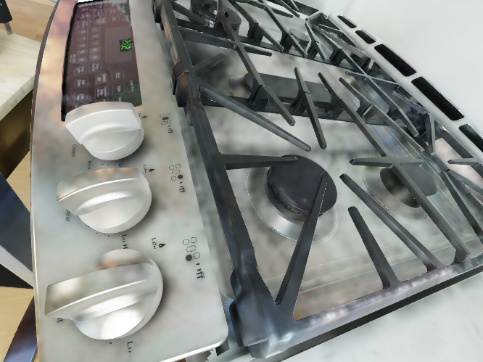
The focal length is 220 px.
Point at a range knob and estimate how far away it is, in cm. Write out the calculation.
Location: (115, 122)
Edge pixels: (75, 138), (141, 122)
Span in pixels = √((141 - 75)² + (138 - 122)²) = 68 px
Actual span ≈ 5.5 cm
Depth = focal length × actual span / span in pixels = 220 × 5.5 / 68 = 17.8 cm
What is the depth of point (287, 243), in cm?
25.8
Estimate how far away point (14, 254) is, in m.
0.52
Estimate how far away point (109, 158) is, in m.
0.19
